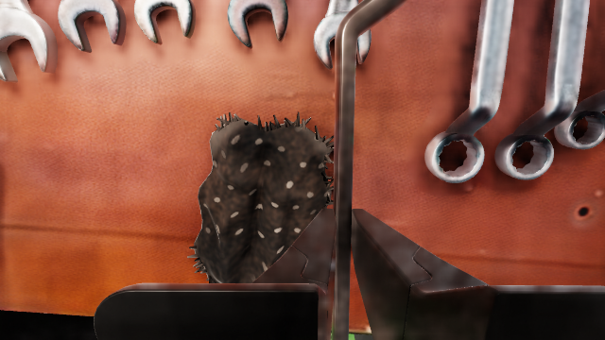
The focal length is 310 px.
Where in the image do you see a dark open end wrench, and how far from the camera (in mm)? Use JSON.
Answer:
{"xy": [238, 9], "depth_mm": 144}

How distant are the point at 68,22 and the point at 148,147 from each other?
67 millimetres

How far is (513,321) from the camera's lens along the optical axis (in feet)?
0.125

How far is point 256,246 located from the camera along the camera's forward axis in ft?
0.542

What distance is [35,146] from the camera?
16.4 cm

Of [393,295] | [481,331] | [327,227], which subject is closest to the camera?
[481,331]

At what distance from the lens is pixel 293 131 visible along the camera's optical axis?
153 mm

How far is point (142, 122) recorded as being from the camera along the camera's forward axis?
0.161 meters

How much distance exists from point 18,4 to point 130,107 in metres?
0.065

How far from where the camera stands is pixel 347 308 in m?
0.112

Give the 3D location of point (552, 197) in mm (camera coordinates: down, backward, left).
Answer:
(15, -166, -133)

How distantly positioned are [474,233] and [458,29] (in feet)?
0.349

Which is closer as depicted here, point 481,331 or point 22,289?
point 481,331

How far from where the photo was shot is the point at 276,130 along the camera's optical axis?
0.154 metres

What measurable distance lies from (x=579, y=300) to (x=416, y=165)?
130mm

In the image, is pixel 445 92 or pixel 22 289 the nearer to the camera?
pixel 445 92

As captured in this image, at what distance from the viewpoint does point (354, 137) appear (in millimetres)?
161

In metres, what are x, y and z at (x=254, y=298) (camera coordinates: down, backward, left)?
(0.016, -0.038, 0.006)
